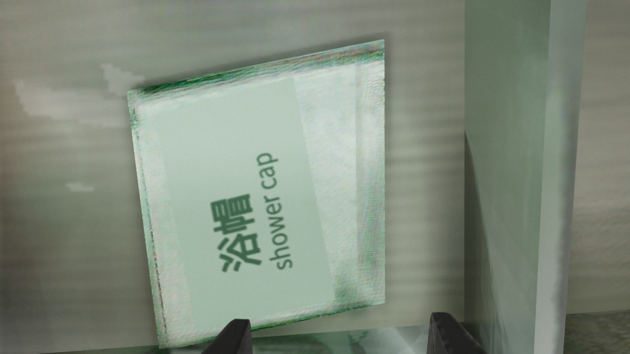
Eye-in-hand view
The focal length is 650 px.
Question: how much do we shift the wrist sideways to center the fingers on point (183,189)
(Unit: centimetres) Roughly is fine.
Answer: 5 cm left

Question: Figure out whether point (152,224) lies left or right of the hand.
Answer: left

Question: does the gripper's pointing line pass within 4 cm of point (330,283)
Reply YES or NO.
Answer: NO

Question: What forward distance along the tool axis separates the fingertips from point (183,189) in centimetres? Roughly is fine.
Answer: roughly 10 cm

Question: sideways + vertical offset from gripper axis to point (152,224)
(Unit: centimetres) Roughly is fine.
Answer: 6 cm left, then 5 cm down

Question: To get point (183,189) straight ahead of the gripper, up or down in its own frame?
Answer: down

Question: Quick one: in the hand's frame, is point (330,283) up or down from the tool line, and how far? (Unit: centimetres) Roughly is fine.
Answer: 7 cm down

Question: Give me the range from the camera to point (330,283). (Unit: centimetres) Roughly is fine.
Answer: roughly 23 cm

